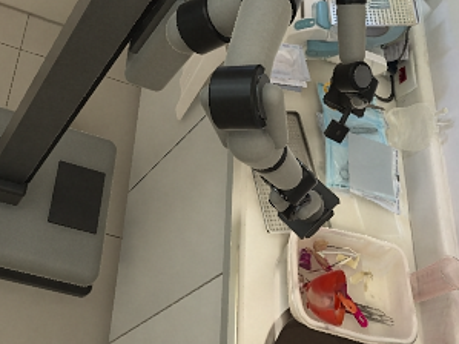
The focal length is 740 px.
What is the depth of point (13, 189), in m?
2.018
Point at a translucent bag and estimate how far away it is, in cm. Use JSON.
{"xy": [416, 129], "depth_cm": 183.0}
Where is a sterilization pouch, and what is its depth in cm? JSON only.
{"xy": [379, 186], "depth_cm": 176.8}
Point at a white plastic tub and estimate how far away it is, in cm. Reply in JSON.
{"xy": [389, 266], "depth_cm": 163.2}
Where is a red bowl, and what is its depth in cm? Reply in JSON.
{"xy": [326, 310], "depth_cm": 143.8}
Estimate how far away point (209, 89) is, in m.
0.973
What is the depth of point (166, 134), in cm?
220.6
